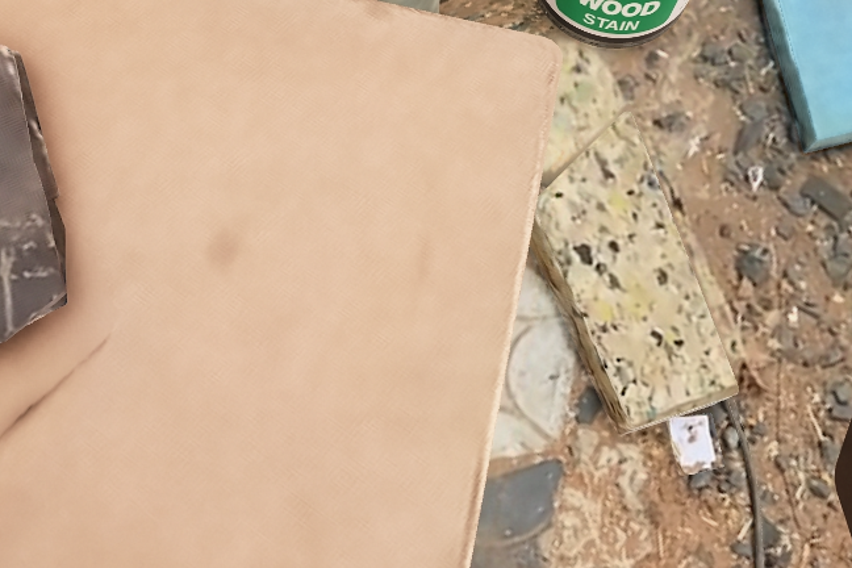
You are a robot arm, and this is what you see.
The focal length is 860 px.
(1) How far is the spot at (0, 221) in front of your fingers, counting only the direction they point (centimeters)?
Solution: 18.2
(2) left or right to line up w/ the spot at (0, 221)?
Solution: left
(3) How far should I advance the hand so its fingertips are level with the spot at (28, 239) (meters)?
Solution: 0.179
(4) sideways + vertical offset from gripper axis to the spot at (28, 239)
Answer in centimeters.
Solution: left by 12.6, then down by 7.2
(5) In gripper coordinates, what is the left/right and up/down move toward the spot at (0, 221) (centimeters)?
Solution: left by 13.5, then down by 6.7
